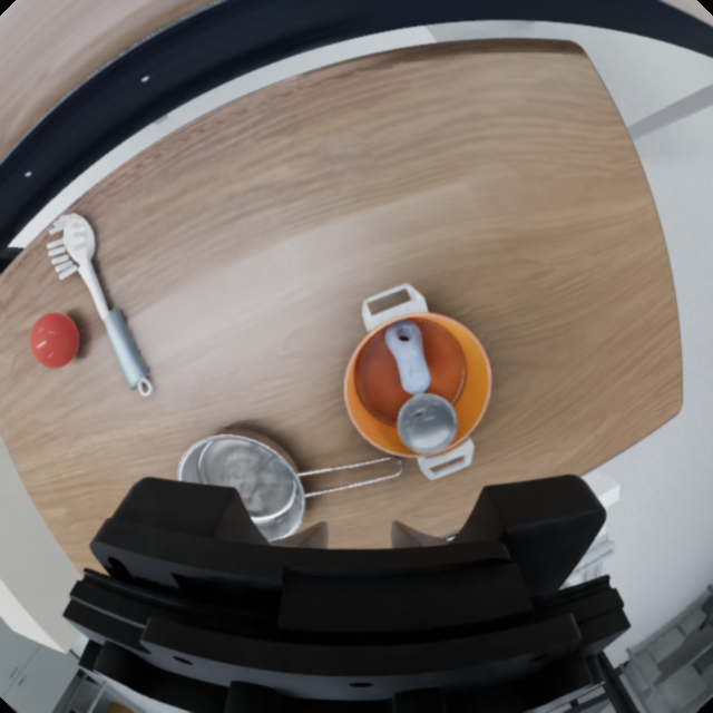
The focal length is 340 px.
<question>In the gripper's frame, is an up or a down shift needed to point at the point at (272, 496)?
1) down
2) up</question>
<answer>1</answer>
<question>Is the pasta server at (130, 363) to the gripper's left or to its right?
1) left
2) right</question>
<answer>1</answer>
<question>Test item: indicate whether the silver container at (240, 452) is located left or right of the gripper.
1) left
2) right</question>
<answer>1</answer>
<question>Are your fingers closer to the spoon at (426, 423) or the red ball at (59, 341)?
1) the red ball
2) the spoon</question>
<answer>2</answer>
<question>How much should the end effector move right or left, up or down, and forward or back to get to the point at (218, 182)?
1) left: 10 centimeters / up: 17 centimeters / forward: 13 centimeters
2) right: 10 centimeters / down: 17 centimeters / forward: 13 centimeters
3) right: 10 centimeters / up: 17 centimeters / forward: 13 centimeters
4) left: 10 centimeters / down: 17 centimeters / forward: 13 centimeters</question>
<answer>1</answer>
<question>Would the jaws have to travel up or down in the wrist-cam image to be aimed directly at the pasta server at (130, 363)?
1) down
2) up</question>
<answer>2</answer>
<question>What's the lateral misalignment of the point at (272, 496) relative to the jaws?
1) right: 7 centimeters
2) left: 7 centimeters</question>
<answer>2</answer>
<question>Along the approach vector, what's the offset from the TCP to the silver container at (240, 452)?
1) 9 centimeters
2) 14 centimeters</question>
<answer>1</answer>
